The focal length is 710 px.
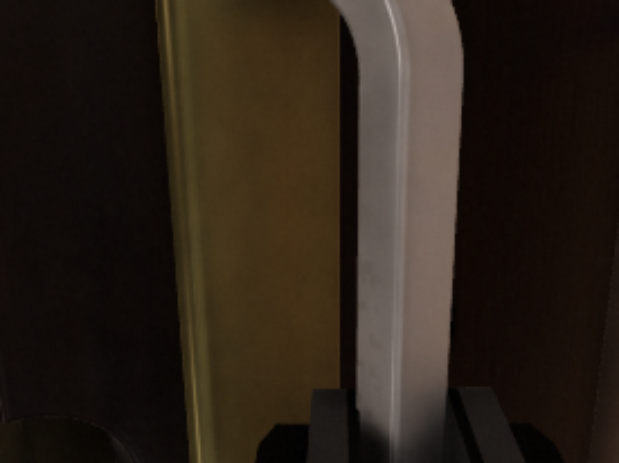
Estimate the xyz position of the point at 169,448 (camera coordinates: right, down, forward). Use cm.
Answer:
(-2.2, 3.4, 11.1)

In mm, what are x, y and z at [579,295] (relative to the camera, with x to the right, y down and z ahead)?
(83, 19, 213)

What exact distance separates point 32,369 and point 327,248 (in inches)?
1.98

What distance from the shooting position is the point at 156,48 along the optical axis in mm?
94

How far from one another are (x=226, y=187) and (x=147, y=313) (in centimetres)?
2.1

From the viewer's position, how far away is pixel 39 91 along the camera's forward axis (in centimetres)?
8.5

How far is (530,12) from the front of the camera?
16.0cm

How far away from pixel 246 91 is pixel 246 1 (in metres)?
0.01

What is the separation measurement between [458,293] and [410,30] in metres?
0.10

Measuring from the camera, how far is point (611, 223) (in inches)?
8.54

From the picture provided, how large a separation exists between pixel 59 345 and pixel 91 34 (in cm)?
4.0

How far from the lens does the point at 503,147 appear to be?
0.543 feet

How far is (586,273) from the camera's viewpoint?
0.21 metres

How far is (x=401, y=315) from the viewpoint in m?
0.09

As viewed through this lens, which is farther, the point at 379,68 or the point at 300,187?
the point at 300,187

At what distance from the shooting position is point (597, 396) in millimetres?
245

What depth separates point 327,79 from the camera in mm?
112

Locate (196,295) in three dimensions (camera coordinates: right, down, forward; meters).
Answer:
(-0.016, 0.009, 0.104)

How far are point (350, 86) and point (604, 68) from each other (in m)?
0.10
